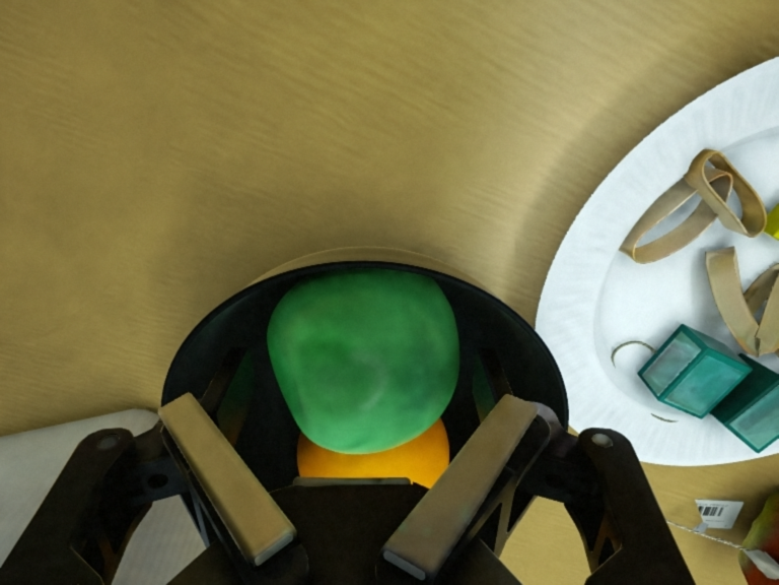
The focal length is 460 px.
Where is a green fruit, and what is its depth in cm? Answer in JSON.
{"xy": [352, 331], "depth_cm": 15.0}
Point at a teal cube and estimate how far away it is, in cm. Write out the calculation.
Location: (704, 361)
Edge pixels: (654, 397), (703, 333)
Size in the image = √((703 − 654)² + (397 − 333)²) = 81 px
True size ≈ 4.3 cm
Depth = focal length × true size / size in the image = 460 × 4.3 / 81 = 24.4 cm
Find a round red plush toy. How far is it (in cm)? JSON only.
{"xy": [765, 533], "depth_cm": 28.9}
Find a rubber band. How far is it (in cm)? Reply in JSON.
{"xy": [714, 184], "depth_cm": 20.5}
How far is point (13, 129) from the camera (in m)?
0.20
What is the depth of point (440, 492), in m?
0.10
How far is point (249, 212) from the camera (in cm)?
21.8
